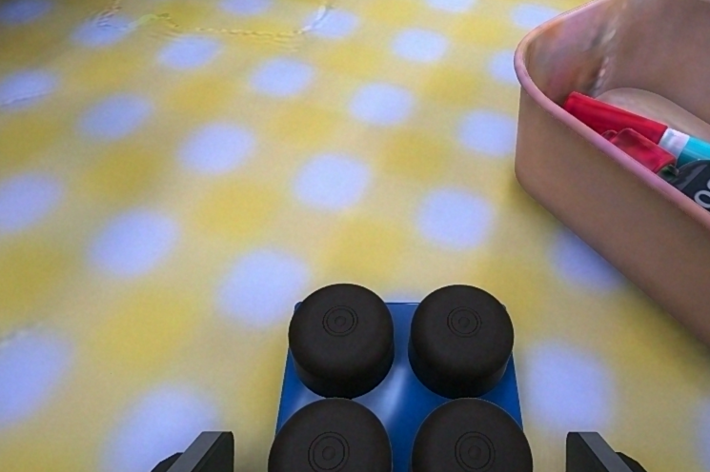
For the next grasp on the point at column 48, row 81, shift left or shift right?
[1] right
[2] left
[2] left
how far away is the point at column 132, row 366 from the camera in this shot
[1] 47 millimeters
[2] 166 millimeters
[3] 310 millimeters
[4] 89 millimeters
[2] 166 millimeters
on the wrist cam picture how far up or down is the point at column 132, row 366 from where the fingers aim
up by 17 millimeters
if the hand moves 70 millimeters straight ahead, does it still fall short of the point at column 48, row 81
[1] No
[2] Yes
[2] Yes
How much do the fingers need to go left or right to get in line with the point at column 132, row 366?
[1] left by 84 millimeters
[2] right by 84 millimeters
[1] left by 84 millimeters
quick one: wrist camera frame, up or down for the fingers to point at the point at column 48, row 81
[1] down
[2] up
[2] up
